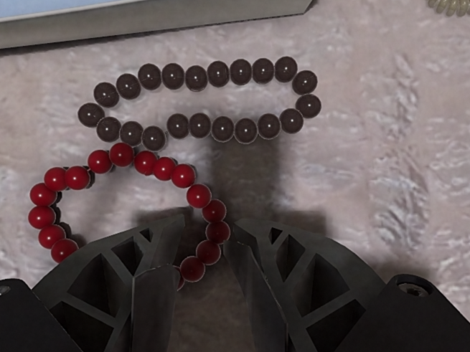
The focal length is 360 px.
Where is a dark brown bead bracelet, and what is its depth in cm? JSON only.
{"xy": [183, 127], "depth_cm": 13.8}
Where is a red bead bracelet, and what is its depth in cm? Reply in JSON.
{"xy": [201, 193], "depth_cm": 13.3}
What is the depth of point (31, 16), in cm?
11.6
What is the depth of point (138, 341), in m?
0.066
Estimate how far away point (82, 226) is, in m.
0.144
